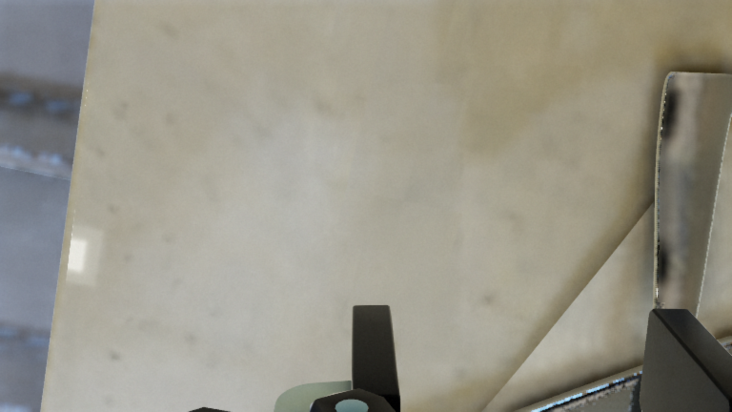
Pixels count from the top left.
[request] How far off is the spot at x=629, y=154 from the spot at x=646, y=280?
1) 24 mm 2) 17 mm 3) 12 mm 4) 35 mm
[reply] 4) 35 mm
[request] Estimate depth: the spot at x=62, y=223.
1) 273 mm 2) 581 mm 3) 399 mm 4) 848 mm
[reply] 3) 399 mm
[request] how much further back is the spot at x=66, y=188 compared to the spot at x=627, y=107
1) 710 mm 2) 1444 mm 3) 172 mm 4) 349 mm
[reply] 3) 172 mm
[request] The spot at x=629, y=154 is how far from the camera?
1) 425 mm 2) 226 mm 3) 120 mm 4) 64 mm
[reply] 2) 226 mm
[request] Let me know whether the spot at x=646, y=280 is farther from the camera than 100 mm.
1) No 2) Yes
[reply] 2) Yes
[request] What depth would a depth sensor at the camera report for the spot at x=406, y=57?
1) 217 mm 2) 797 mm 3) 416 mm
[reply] 1) 217 mm
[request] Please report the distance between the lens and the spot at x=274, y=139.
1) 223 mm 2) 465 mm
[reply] 1) 223 mm
